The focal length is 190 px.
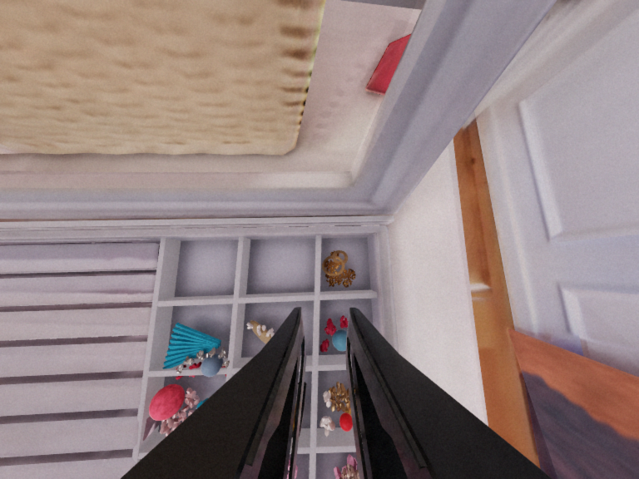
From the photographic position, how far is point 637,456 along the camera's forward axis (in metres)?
0.51

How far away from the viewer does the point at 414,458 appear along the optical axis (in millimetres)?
28

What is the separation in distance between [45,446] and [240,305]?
13.4 cm

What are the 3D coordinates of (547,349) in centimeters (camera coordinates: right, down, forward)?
(85.9, 41.5, 71.3)

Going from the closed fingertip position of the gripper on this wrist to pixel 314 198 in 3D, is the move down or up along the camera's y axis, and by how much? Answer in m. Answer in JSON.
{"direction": "up", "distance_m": 0.063}

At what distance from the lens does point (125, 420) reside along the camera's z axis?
0.12 metres

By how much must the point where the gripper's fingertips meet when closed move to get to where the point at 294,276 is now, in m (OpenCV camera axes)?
(-0.022, -0.008, 0.060)

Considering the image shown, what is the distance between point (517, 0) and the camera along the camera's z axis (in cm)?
4.6

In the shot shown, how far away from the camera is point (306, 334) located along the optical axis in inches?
5.60

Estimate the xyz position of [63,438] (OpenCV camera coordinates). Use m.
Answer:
(-0.154, 0.120, 0.114)

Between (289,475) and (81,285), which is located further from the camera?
(81,285)

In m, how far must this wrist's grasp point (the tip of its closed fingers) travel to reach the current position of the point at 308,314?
0.06

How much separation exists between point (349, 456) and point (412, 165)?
0.18 meters

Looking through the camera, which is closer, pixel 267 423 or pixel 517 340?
pixel 267 423

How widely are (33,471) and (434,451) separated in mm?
228

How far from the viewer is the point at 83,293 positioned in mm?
126

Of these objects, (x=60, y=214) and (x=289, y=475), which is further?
(x=60, y=214)

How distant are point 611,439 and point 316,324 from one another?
1.11 m

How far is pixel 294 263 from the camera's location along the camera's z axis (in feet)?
0.49

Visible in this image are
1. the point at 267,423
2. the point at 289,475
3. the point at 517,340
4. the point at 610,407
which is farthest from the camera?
the point at 517,340

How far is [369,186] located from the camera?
0.11 m

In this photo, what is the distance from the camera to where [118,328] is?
0.12 meters

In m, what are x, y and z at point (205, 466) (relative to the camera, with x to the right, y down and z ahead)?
(-0.016, 0.032, 0.027)

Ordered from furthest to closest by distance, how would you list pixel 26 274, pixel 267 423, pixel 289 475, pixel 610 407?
pixel 610 407 → pixel 26 274 → pixel 289 475 → pixel 267 423

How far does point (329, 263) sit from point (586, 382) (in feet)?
3.48

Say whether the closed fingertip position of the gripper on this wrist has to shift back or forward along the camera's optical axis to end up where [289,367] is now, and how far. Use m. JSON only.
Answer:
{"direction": "back", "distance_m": 0.035}

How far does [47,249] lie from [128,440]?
0.444 feet
